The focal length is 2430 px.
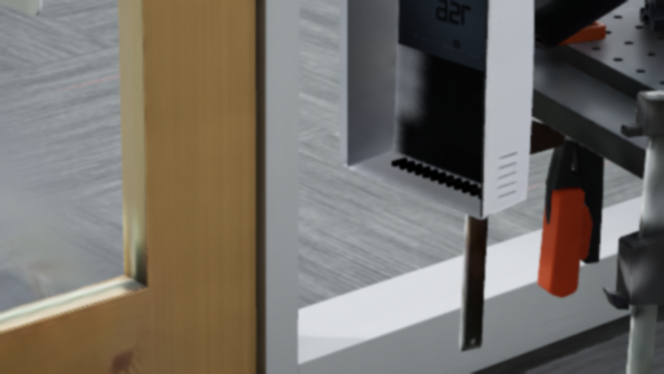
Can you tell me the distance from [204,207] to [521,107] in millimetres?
1863

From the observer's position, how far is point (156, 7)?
2645 millimetres

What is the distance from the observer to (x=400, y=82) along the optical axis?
0.981 metres

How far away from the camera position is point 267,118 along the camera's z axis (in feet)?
9.122

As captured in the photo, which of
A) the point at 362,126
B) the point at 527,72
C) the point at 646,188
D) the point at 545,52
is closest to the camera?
the point at 527,72

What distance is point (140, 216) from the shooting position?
2729 mm

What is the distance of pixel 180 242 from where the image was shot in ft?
9.068

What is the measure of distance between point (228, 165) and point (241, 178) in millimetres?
28

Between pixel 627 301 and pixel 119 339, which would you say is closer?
pixel 627 301

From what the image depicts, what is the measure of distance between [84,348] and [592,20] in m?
1.786

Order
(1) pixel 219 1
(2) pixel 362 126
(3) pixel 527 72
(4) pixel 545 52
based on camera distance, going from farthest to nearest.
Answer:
1. (1) pixel 219 1
2. (4) pixel 545 52
3. (2) pixel 362 126
4. (3) pixel 527 72

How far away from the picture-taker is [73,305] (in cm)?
270.0

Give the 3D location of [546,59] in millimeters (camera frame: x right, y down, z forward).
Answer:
(140, -83, 1581)

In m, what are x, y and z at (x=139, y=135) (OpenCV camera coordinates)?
(-0.213, -0.057, 2.694)

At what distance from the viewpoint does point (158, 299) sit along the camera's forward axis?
276.7 centimetres

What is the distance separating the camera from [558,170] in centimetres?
161.0

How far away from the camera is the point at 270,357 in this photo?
9.483 feet

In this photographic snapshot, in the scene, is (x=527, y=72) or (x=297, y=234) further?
(x=297, y=234)

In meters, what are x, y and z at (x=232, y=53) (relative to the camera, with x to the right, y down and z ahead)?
(-0.112, -0.150, 2.736)

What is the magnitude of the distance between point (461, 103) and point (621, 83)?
1.895 feet

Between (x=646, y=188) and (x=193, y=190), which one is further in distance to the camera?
(x=193, y=190)

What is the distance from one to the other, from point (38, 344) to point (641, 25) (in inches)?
47.95

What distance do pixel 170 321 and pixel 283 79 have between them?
1.001 feet
